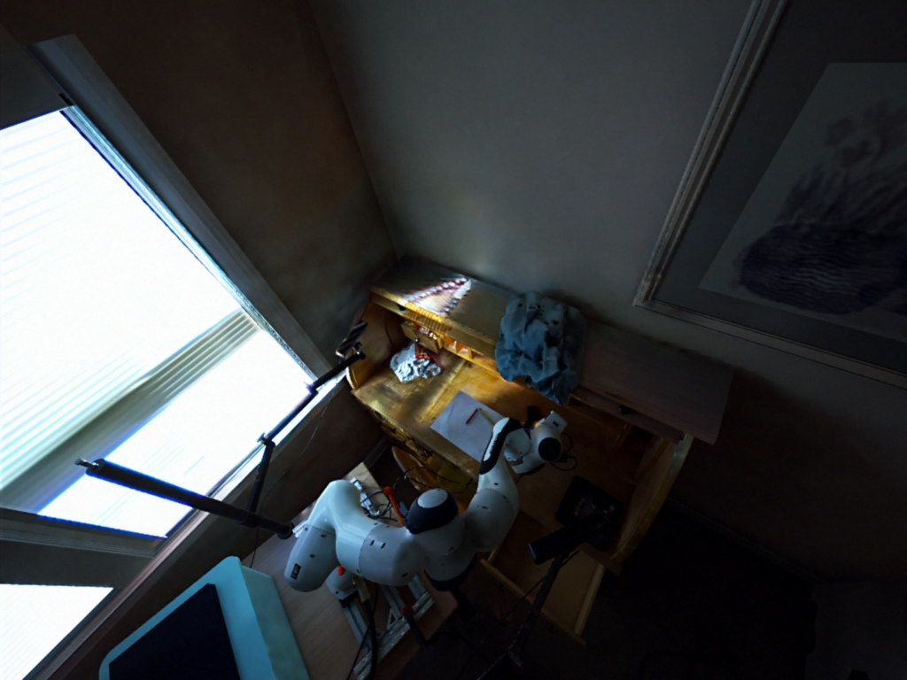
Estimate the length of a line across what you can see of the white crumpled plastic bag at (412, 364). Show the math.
Real size ≈ 17.9 cm
Edges: (396, 375), (428, 354)
Size in the image = √((428 - 396)² + (375 - 354)²) = 38 px
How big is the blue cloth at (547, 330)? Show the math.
Real size ≈ 29.2 cm
Edges: (525, 383), (560, 302)
Size in the image = √((560 - 525)² + (383 - 302)²) = 88 px
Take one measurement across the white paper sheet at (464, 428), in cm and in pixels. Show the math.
Real size ≈ 21.1 cm
Edges: (455, 444), (482, 403)
Size in the image = √((482 - 455)² + (444 - 403)²) = 49 px
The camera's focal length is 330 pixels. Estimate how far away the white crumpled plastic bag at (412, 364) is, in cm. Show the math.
Depth = focal length · real size / size in the image = 330 · 17.9 / 38 = 155.4 cm
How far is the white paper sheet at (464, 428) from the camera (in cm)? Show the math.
Depth = focal length · real size / size in the image = 330 · 21.1 / 49 = 142.1 cm
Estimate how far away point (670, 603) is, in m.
1.52
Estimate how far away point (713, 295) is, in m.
0.83
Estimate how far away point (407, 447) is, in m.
1.80
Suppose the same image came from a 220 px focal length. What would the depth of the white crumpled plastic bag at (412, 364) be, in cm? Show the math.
Depth = focal length · real size / size in the image = 220 · 17.9 / 38 = 103.6 cm
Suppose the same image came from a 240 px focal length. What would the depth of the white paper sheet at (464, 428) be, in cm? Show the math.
Depth = focal length · real size / size in the image = 240 · 21.1 / 49 = 103.3 cm
